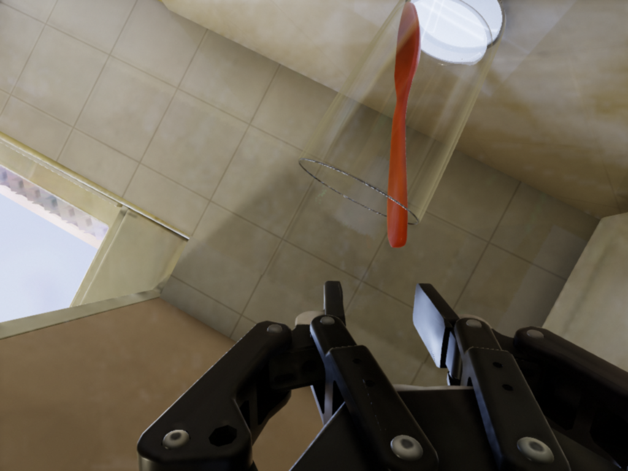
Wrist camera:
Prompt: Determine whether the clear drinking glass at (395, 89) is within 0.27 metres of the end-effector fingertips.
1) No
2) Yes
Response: 2)

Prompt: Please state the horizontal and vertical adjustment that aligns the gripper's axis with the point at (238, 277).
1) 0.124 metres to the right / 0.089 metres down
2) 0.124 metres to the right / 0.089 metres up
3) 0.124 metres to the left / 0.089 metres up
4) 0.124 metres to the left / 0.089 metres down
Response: 4)

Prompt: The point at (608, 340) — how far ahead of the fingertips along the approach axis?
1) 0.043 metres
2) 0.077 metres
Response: 2)

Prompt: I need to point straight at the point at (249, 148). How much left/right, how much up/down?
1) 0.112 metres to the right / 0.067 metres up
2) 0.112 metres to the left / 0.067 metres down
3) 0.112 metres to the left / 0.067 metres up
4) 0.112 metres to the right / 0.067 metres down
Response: 3)

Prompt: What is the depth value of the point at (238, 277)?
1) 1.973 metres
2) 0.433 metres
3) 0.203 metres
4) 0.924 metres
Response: 2)

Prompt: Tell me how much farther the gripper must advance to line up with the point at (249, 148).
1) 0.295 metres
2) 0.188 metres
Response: 1)

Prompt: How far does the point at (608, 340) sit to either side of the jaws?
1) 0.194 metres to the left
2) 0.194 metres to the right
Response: 2)

